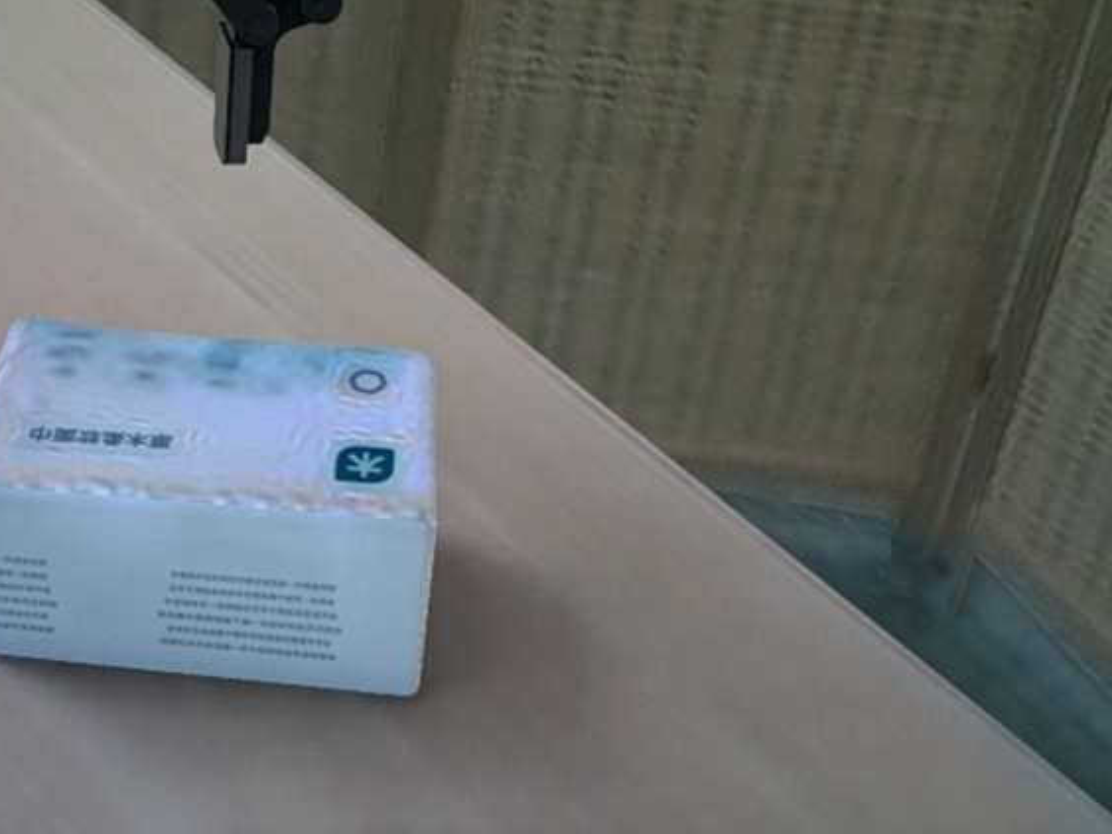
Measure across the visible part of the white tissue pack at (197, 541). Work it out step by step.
Real size ≈ 11.2 cm
Opposite edges: (186, 674), (216, 337)
Apparent size = sqrt((216 - 186)^2 + (674 - 337)^2) = 338 px
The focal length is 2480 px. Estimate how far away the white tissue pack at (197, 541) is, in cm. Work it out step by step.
Depth = focal length * real size / apparent size = 2480 * 11.2 / 338 = 82.2 cm
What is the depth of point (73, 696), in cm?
80.2
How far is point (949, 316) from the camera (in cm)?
189.7
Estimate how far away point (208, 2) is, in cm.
169.0
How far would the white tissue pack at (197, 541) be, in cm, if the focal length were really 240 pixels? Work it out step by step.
Depth = focal length * real size / apparent size = 240 * 11.2 / 338 = 8.0 cm
